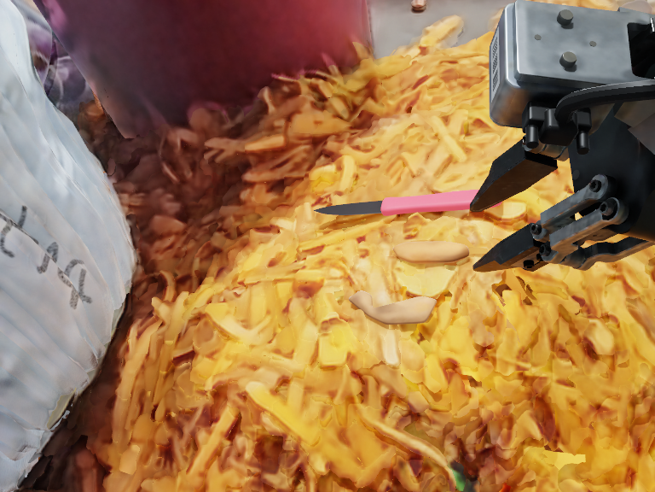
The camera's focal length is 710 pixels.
Q1. Which has the larger depth value, the carrot offcut seen at x=385, y=315 or pixel x=49, y=372?
A1. pixel x=49, y=372

Q2. Along the viewing direction, how far away is pixel x=373, y=122 in centimeters?
A2. 76.0 cm

Q3. Please tell me the depth of the small knife seen at x=453, y=201 as seen from the camera. In centimeters, please.
A3. 55.6 cm

Q4. Let me know the depth of pixel x=645, y=69. In centimeters, please.
A4. 26.9 cm

Q5. Checking: how far is pixel x=136, y=129 from my camera right now in centimeters?
A5. 91.0 cm

